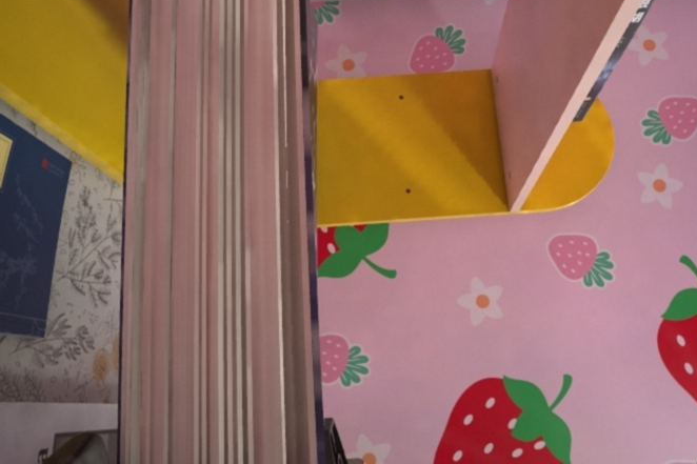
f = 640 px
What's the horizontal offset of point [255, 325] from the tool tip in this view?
2.5 centimeters to the left
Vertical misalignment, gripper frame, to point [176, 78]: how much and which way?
4.6 centimeters up
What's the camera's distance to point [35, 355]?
~44.2 centimeters
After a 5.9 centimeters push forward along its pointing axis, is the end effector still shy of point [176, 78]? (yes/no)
no
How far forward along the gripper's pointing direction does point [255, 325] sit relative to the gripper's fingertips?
~1.6 centimeters
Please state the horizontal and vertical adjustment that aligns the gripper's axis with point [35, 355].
25.4 centimeters to the left, 24.2 centimeters down
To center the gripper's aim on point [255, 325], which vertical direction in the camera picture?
up
